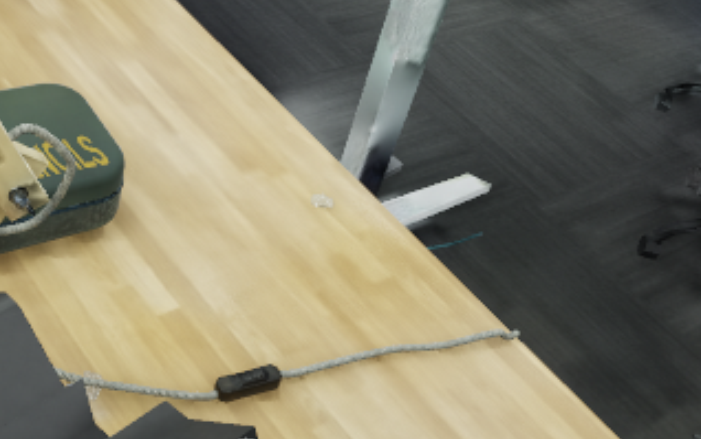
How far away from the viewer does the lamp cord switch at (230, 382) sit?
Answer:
Depth: 89.2 centimetres.
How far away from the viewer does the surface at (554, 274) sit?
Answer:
Depth: 230.7 centimetres.
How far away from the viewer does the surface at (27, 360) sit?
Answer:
Depth: 37.3 centimetres.
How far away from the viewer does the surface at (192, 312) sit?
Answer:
Depth: 96.4 centimetres.
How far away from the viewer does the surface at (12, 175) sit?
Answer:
Depth: 66.9 centimetres.
